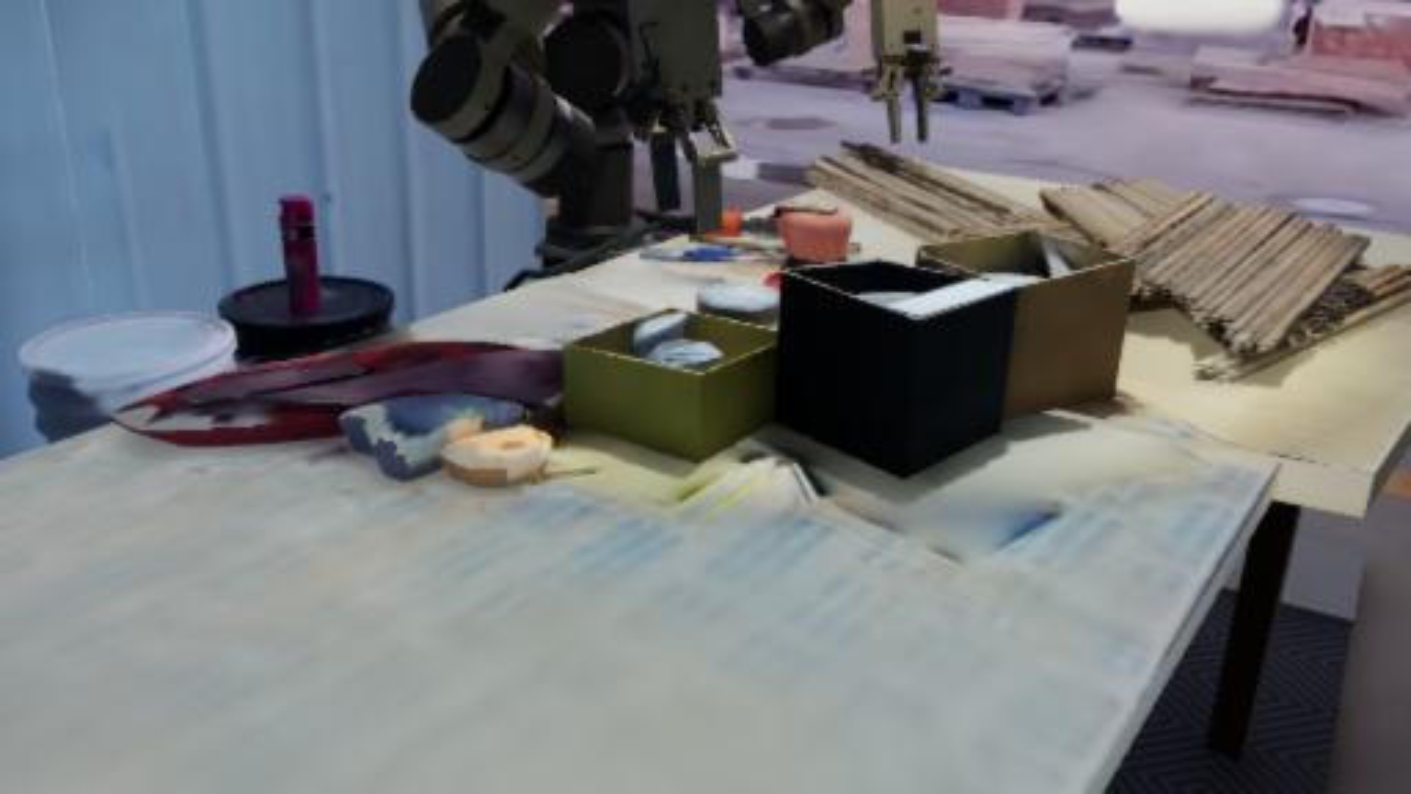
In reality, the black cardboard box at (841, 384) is 17.7cm wide.
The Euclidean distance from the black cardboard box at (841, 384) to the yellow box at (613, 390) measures 17.2cm.
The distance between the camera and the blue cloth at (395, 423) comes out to 87.6cm.
